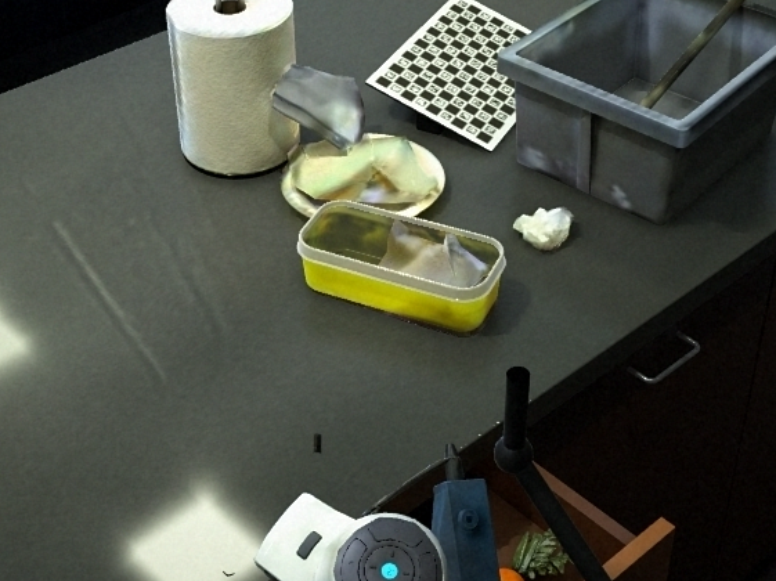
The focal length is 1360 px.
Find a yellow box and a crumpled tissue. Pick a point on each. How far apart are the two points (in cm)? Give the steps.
Yellow box: at (347, 282), depth ≈ 156.3 cm
Crumpled tissue: at (549, 228), depth ≈ 166.4 cm
Gap across the image ≈ 24.7 cm
Depth gap = 166.4 - 156.3 = 10.1 cm
Total distance = sqrt(gap across the image^2 + depth gap^2) = sqrt(24.7^2 + 10.1^2) = 26.7 cm
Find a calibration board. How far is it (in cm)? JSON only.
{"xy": [447, 94], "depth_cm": 189.8}
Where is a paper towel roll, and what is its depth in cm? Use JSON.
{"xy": [253, 74], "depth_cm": 169.5}
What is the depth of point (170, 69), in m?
2.01
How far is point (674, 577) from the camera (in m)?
2.07
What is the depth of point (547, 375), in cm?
148.8
